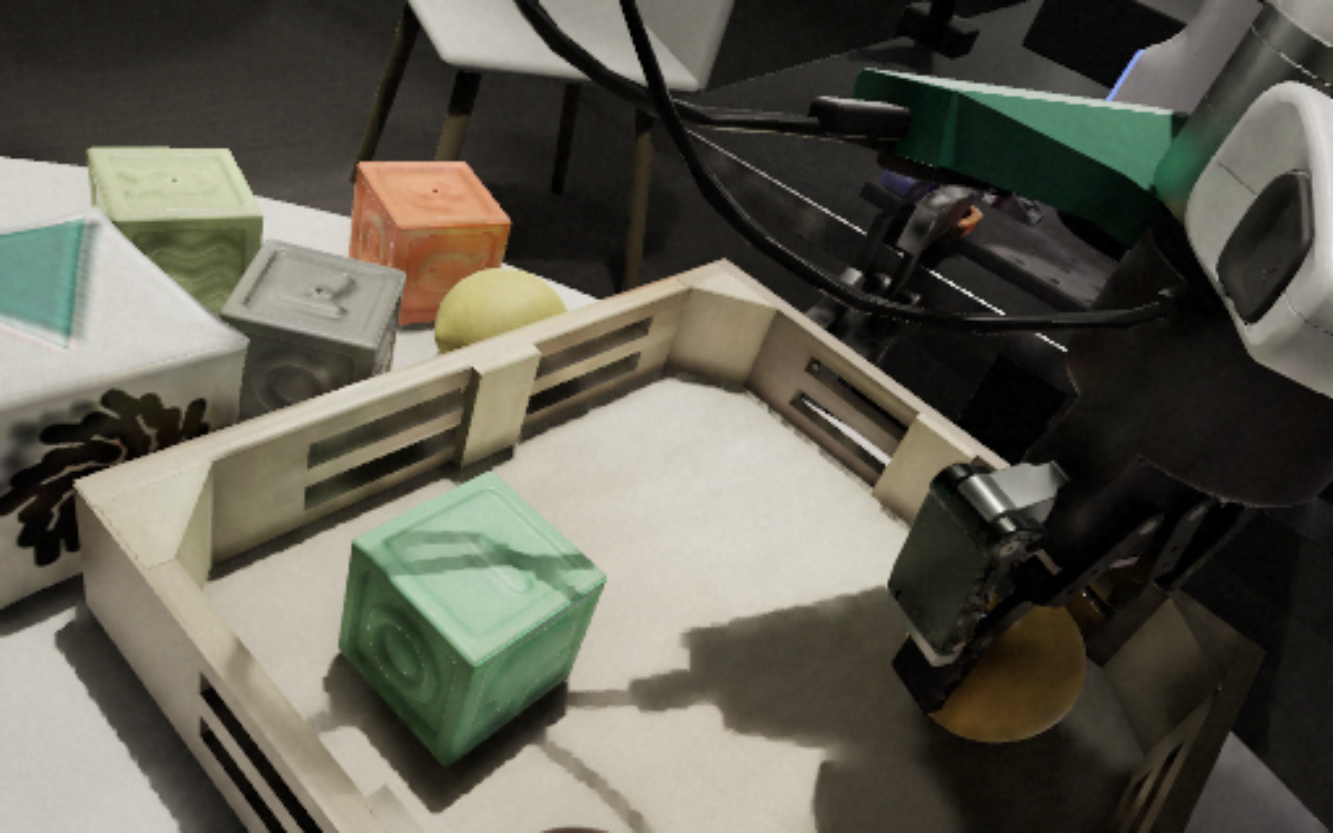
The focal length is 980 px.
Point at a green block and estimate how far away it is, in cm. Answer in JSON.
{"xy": [456, 665], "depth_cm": 26.3}
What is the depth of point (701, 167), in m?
0.235
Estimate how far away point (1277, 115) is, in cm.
20.4
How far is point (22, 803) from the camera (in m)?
0.256
